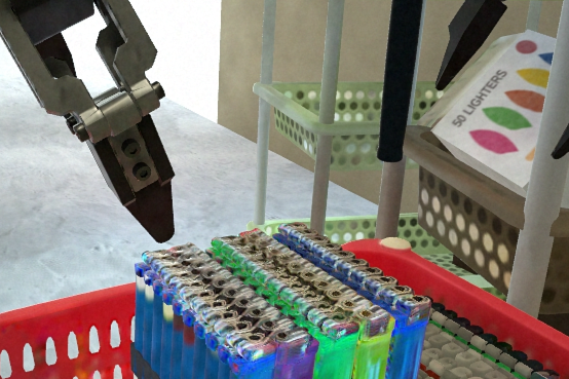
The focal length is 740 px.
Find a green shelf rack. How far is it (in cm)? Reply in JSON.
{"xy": [340, 139], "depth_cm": 103.2}
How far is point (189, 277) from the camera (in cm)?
41.9
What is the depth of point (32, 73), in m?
0.209
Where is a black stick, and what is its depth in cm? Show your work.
Location: (387, 147)
Endpoints: (387, 41), (417, 45)
Apparent size = sqrt((417 - 387)**2 + (45 - 41)**2) = 30 px
True size ~ 2.8 cm
Depth = focal length * true size / apparent size = 740 * 2.8 / 30 = 69.1 cm
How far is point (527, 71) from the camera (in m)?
0.654
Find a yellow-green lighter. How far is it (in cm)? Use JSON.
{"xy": [373, 373], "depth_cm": 39.2}
